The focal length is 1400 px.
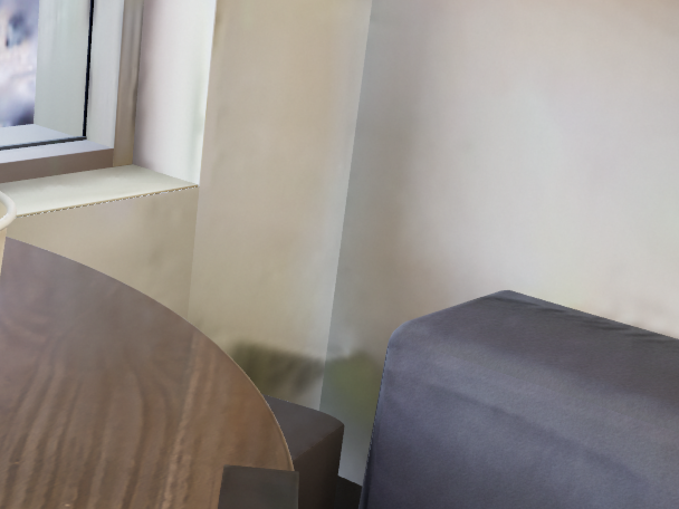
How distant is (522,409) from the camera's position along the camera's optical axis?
1.524m

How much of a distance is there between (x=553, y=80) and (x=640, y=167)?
0.534ft

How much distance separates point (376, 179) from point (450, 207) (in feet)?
0.423

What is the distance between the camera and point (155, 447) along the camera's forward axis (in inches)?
19.94

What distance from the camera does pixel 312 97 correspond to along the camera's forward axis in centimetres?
195.7

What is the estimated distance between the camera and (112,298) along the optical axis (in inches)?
26.54

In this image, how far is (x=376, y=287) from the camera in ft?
6.811

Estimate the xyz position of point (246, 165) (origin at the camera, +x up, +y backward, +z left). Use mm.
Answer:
(118, -1880, 125)

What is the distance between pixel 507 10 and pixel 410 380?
554 mm

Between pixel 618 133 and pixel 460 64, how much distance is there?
246 millimetres

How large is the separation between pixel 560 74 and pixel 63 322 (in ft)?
4.297

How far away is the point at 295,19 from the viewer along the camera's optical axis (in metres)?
1.884

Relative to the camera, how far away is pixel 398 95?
6.578 ft

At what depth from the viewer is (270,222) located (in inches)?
76.98

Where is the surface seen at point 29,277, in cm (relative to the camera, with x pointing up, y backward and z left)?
(-1.1, -69.4, 15.6)

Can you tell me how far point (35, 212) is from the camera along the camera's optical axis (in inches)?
62.78

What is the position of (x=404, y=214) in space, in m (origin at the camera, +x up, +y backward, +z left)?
(0.056, -2.027, -0.092)
